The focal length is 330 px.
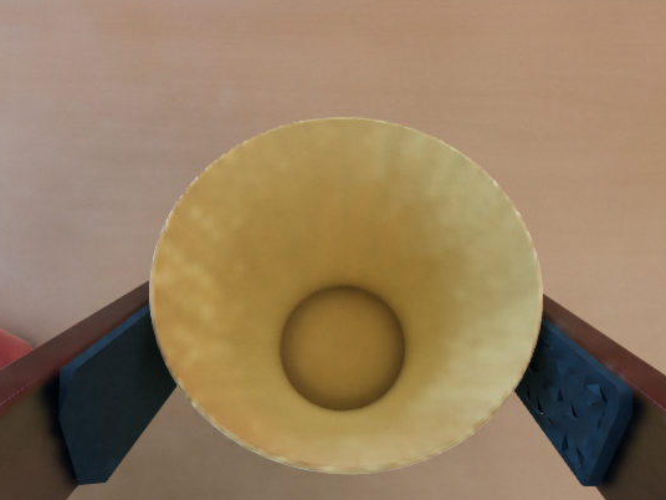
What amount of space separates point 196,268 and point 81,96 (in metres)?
0.290

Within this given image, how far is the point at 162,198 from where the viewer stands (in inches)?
9.00

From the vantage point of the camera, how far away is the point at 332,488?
14.5 centimetres

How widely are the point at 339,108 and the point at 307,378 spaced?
0.216 m

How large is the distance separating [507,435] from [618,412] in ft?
0.456

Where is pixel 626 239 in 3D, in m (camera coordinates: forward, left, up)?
(0.206, -0.192, 0.007)

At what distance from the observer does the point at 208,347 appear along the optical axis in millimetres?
73

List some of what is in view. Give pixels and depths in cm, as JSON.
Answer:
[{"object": "yellow plastic cup", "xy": [318, 260], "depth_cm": 12.9}]

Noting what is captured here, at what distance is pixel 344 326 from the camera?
0.457 ft

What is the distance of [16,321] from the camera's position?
18.8 centimetres

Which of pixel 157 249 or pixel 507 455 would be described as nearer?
pixel 157 249

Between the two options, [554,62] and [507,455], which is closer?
[507,455]

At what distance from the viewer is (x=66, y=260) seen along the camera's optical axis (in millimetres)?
207

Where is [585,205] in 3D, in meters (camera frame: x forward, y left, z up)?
(0.219, -0.174, 0.030)

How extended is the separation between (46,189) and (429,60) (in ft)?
1.026

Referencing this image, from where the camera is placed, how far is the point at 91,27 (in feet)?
1.071

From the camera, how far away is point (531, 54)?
0.304m
